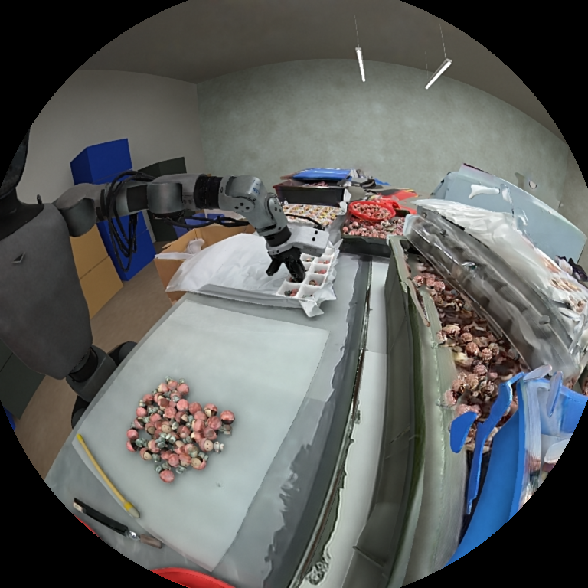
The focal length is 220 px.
<question>Estimate the distance from the camera to point (498, 240). Answer in centimetres. Use a full sentence.</question>
<answer>In this image, the depth of point (498, 240) is roughly 18.7 cm.</answer>
<question>Does the camera see point (163, 191) at a greater distance than the stacked trays at (503, 305)? (yes/no)</question>
<answer>yes</answer>
<question>Does the lined cell tray at (329, 293) fall at a range of less than 60 cm from the camera? (yes/no)</question>
<answer>yes</answer>
<question>In the actual world, the stacked trays at (503, 305) are how far from the blue lid at (326, 176) in centimetres? Use a full sentence.</question>
<answer>From the stacked trays at (503, 305) to the blue lid at (326, 176) it is 120.6 cm.</answer>
<question>Of the blue lid at (326, 176) and point (154, 400), which one is farther from the camera? Use a full sentence.</question>
<answer>Measured from the camera, the farther of point (154, 400) and the blue lid at (326, 176) is the blue lid at (326, 176).</answer>
<question>Which of point (320, 504) and point (338, 404) is at the greater distance from the camera? Use a full sentence.</question>
<answer>Between point (320, 504) and point (338, 404), the more distant from the lens is point (338, 404).</answer>
